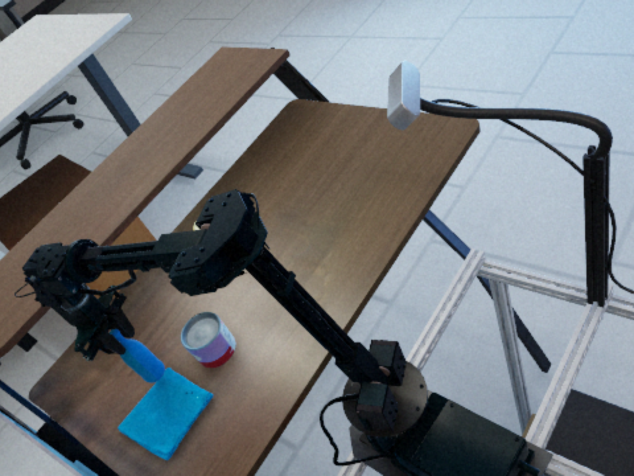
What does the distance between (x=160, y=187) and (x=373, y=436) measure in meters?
0.578

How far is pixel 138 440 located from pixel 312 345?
28.0cm

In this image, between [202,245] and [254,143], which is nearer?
[202,245]

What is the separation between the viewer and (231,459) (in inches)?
29.74

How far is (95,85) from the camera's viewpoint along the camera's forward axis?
2.383 m

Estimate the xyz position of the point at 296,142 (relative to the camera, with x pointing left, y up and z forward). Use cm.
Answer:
(4.2, 19.5, 118.5)

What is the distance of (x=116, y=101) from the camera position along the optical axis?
2.446m

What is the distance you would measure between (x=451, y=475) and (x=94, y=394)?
56.8 cm

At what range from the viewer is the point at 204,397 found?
81.7 centimetres

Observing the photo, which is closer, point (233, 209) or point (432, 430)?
point (233, 209)

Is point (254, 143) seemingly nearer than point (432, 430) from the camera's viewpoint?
No

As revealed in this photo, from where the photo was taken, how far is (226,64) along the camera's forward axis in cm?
123.9

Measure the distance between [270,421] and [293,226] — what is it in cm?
35.8

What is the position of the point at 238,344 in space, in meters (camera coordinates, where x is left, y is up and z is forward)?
(0.120, -0.162, 0.881)

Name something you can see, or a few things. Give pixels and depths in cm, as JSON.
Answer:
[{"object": "folded blue cloth", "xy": [163, 433], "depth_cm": 80.5}, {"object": "can", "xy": [211, 345], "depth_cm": 83.1}, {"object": "blue bottle", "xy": [143, 365], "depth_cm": 80.4}]

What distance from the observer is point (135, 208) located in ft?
3.248

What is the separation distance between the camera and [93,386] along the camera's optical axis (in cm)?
92.3

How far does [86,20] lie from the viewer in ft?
7.153
